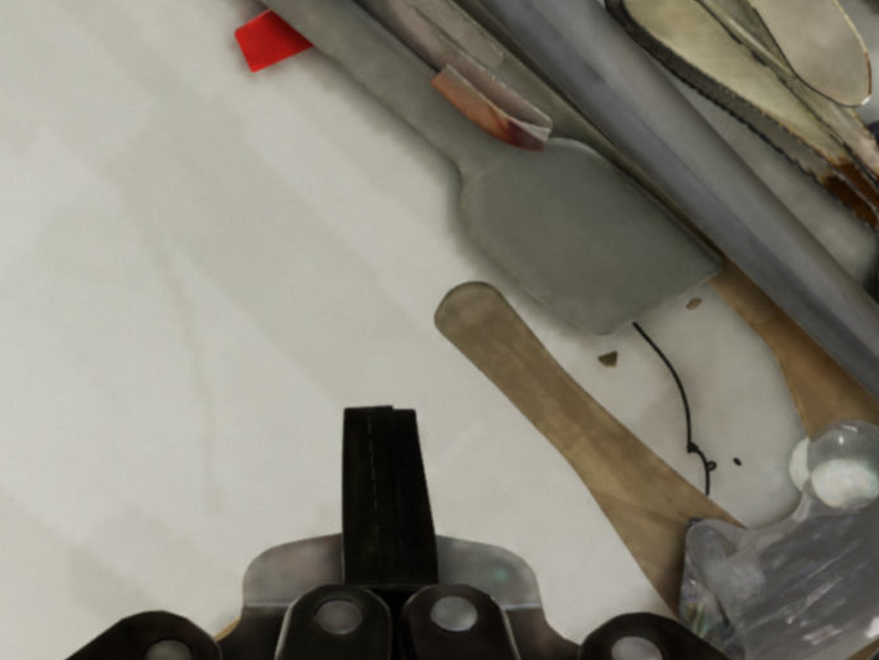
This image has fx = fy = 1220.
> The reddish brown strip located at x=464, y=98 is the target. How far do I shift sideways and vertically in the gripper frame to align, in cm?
Shift 3.8 cm right and 3.4 cm down.
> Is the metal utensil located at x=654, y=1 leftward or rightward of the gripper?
Pretty sure it's right.
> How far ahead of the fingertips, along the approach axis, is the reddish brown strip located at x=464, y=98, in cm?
23.9 cm more.
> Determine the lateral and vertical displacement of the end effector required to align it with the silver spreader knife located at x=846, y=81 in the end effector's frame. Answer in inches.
The gripper should go 6.0 in right and 0.8 in down.
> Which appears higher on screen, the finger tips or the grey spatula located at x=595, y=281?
The grey spatula located at x=595, y=281 is higher in the photo.
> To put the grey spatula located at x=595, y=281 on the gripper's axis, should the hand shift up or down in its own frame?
Shift down.
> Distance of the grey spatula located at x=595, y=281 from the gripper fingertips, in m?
That's about 0.279 m.
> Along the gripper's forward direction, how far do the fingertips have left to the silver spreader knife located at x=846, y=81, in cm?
21.9 cm.
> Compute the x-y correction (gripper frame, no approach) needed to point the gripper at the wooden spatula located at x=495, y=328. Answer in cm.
The in-plane displacement from the gripper axis to the wooden spatula located at x=495, y=328 amounts to 5.6 cm right and 13.1 cm down.
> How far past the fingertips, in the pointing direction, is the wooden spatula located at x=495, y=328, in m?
Roughly 0.253 m.
